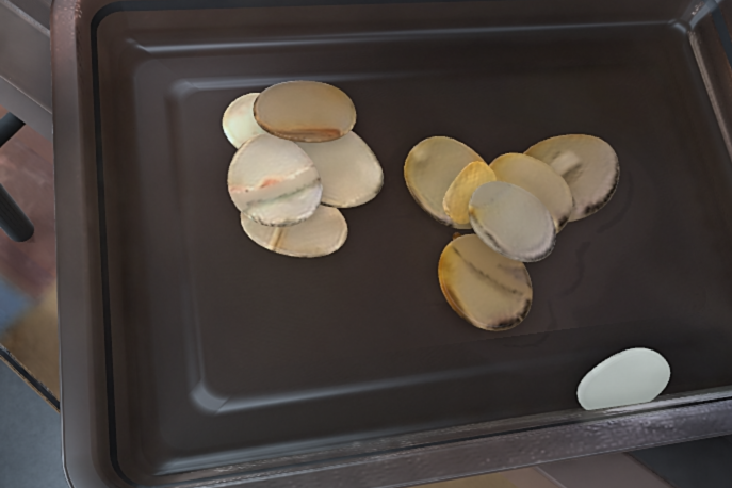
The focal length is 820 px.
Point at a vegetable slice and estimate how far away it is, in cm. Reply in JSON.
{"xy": [280, 181], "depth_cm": 37.0}
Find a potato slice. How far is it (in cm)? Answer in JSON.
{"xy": [485, 278], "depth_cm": 37.1}
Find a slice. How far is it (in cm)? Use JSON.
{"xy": [458, 169], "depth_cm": 39.0}
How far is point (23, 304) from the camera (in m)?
1.19
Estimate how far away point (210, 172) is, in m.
0.38
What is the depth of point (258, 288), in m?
0.36
